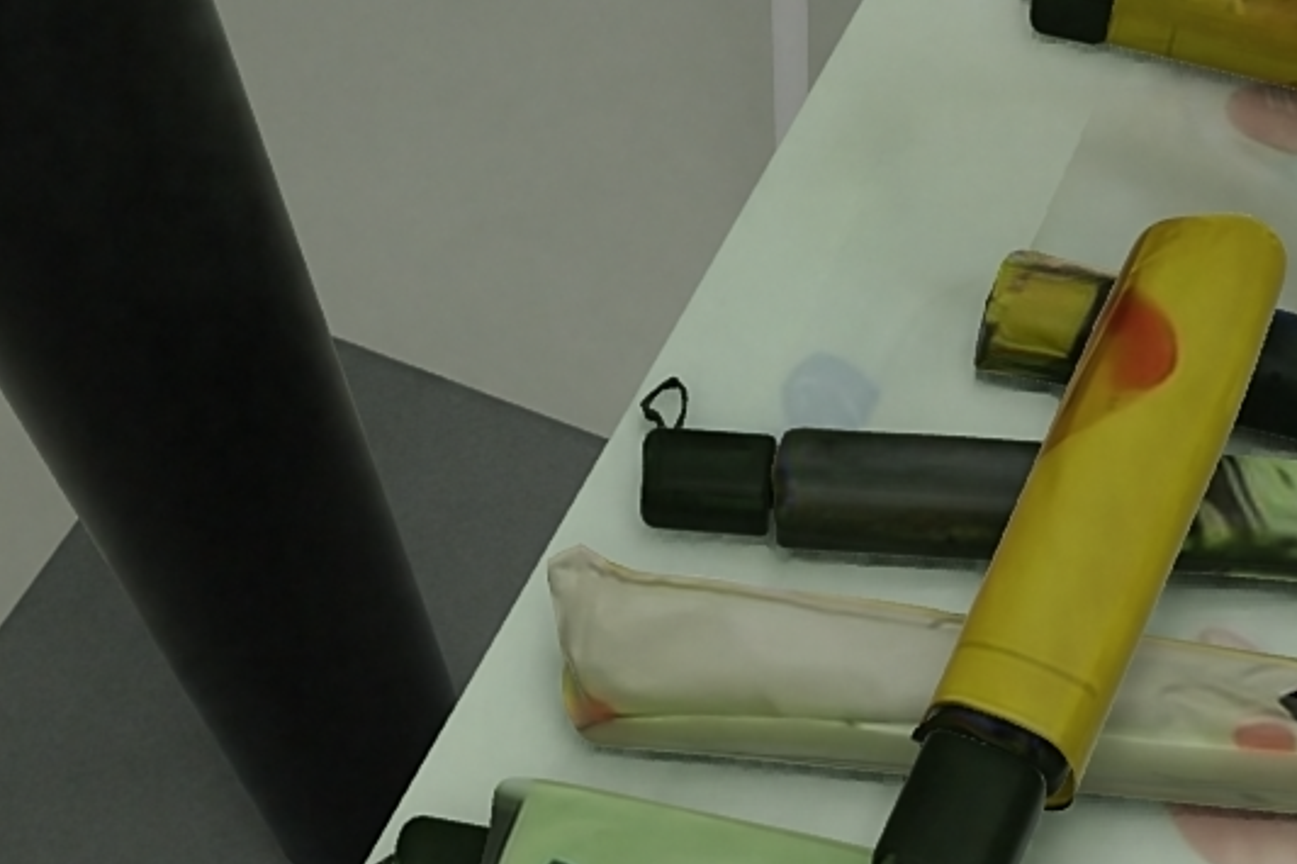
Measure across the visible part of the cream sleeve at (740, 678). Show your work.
True span ≈ 5.7 cm
Edges: (727, 756), (758, 584)
Apparent span = sqrt((758 - 727)^2 + (756 - 584)^2) = 175 px
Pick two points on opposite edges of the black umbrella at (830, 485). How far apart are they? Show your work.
True span ≈ 4.3 cm
Edges: (819, 552), (840, 428)
Apparent span = sqrt((840 - 819)^2 + (552 - 428)^2) = 126 px
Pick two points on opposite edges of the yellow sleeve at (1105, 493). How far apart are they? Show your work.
True span ≈ 4.9 cm
Edges: (1034, 463), (1189, 530)
Apparent span = sqrt((1189 - 1034)^2 + (530 - 463)^2) = 169 px
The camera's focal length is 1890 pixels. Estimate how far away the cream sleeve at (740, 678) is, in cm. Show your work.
Depth = focal length * true span / apparent span = 1890 * 5.7 / 175 = 61.6 cm
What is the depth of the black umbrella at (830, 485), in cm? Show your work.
Depth = focal length * true span / apparent span = 1890 * 4.3 / 126 = 64.5 cm
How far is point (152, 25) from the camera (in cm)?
58.9
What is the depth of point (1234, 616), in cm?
63.8
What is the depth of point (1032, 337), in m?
0.676
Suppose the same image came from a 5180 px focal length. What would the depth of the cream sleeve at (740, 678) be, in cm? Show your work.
Depth = focal length * true span / apparent span = 5180 * 5.7 / 175 = 168.7 cm
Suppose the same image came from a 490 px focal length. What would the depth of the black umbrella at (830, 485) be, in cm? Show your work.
Depth = focal length * true span / apparent span = 490 * 4.3 / 126 = 16.7 cm
